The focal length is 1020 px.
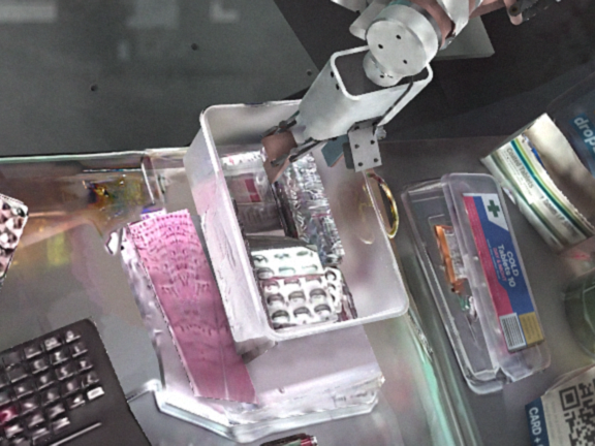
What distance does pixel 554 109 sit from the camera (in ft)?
4.216

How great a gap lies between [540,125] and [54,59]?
65.5 centimetres

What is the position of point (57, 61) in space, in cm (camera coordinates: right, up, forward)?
(-32.9, 22.2, 139.4)

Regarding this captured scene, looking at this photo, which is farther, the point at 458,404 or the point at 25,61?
the point at 25,61

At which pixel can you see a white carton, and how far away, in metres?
(545, 197), 1.190 metres

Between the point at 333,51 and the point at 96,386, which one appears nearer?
the point at 96,386

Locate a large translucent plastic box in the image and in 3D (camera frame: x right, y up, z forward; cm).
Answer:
(232,267), at (-5.9, -4.1, 93.2)

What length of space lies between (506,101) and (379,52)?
1544 mm

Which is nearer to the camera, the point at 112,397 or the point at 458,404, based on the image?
the point at 112,397

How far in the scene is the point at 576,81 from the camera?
201.4 centimetres

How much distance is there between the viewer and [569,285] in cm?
121.4

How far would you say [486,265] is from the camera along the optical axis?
1.126 metres

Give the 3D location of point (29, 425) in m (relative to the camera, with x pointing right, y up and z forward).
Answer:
(-0.219, -0.166, 0.829)

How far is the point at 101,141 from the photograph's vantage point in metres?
1.381

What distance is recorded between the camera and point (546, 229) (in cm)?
121.5

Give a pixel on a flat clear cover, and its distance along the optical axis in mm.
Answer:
(324, 371), 994 mm

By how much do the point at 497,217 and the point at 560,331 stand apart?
15.4cm

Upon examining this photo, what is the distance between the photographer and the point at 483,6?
3.011ft

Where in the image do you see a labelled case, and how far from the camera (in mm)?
(495, 263), 1134 mm

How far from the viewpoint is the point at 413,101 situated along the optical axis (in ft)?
7.432

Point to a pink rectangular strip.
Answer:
(221,378)

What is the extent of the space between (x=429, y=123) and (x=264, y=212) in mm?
1302
